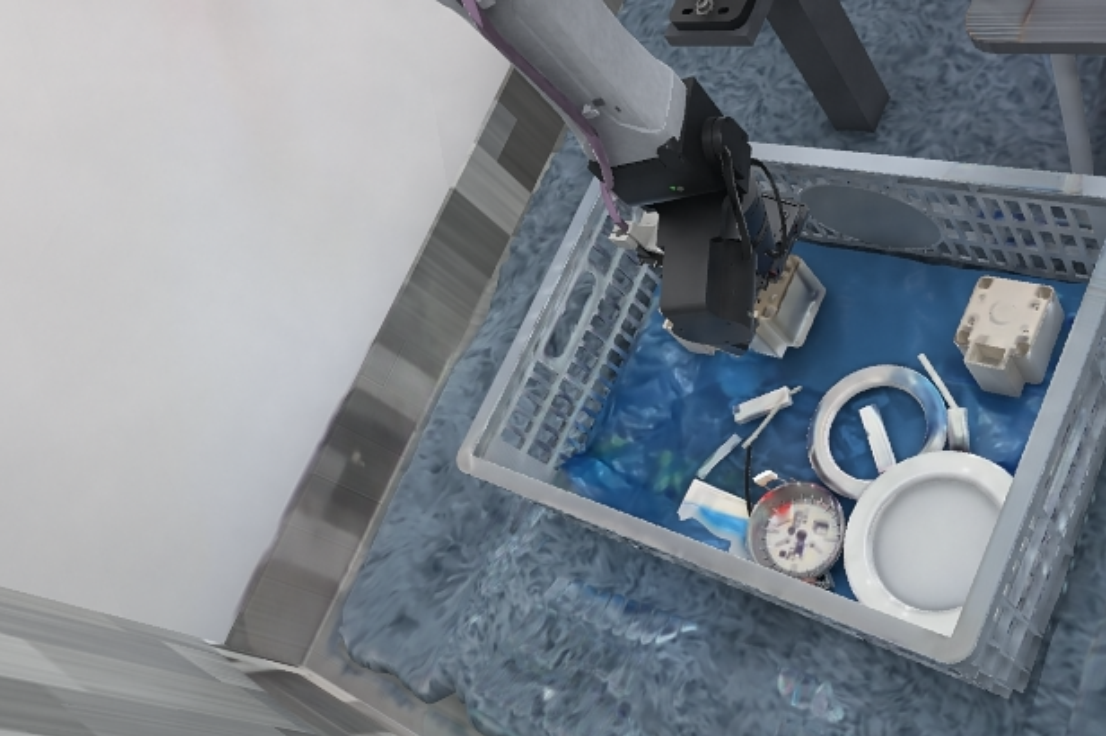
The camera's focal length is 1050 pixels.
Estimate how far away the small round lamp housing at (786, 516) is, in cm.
90.5
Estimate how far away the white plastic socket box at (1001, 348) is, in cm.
83.3
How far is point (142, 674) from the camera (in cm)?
80.2
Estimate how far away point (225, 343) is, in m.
1.003
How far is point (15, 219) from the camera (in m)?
0.840
